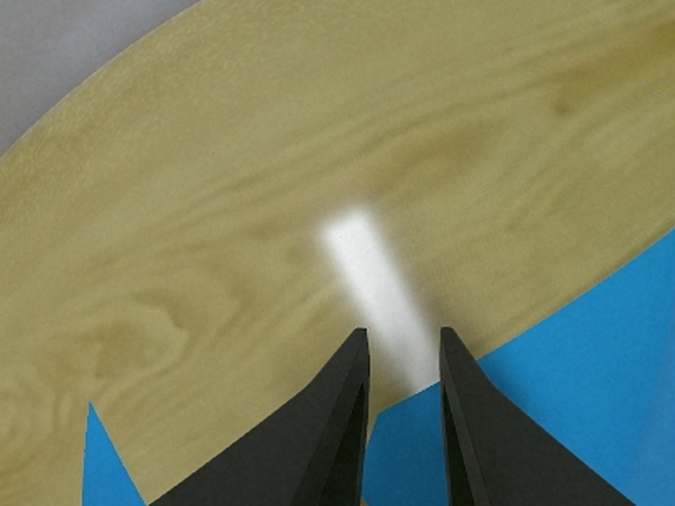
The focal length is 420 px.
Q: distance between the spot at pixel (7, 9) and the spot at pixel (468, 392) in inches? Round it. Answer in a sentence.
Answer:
I'd say 12 inches.
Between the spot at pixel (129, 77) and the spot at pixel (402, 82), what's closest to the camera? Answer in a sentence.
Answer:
That would be the spot at pixel (402, 82).
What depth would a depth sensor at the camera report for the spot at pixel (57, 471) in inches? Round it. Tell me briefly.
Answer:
Somewhere near 8 inches.
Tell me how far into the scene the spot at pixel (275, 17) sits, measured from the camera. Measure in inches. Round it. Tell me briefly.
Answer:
9 inches from the camera.
